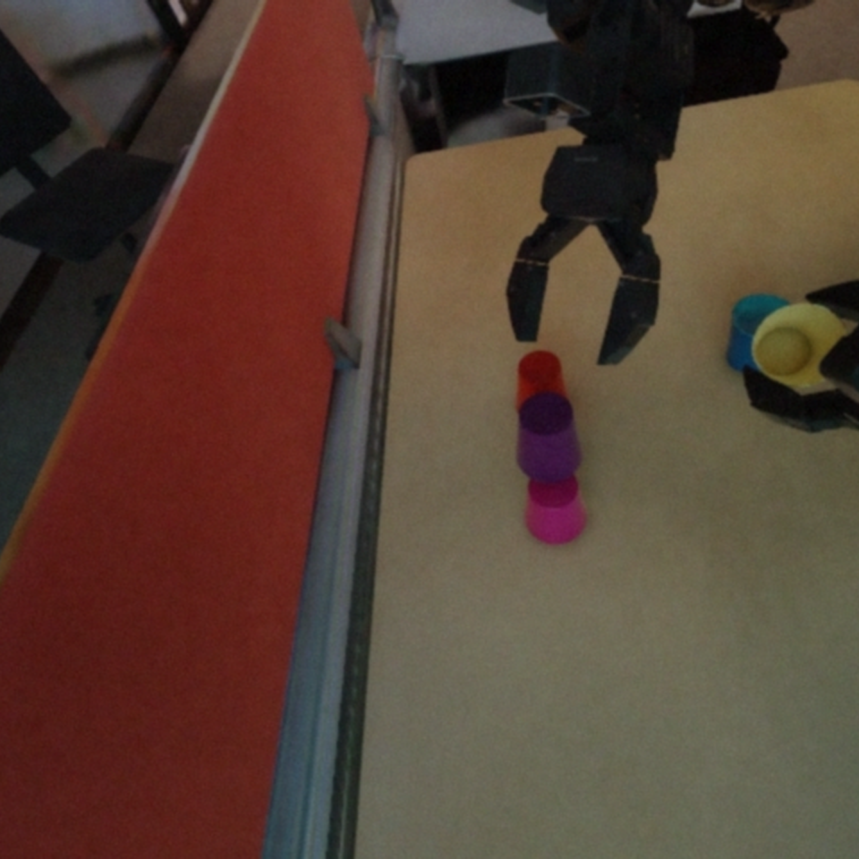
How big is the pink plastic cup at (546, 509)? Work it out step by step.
True size ≈ 7.3 cm
Opposite edges: (524, 509), (586, 509)
Apparent size = 586 - 524 = 62 px
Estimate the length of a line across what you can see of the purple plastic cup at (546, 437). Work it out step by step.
True size ≈ 6.5 cm
Opposite edges: (517, 437), (579, 437)
Apparent size = 579 - 517 = 62 px
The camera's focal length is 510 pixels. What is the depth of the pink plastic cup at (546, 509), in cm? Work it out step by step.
Depth = focal length · true size / apparent size = 510 · 7.3 / 62 = 60.0 cm
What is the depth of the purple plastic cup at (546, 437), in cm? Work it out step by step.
Depth = focal length · true size / apparent size = 510 · 6.5 / 62 = 53.5 cm
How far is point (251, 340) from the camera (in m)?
0.511
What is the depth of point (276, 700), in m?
0.483
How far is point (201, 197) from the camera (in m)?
0.455
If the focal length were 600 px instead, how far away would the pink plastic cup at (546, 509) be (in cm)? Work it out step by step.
Depth = focal length · true size / apparent size = 600 · 7.3 / 62 = 70.6 cm
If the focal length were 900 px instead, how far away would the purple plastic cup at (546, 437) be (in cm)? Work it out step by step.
Depth = focal length · true size / apparent size = 900 · 6.5 / 62 = 94.4 cm
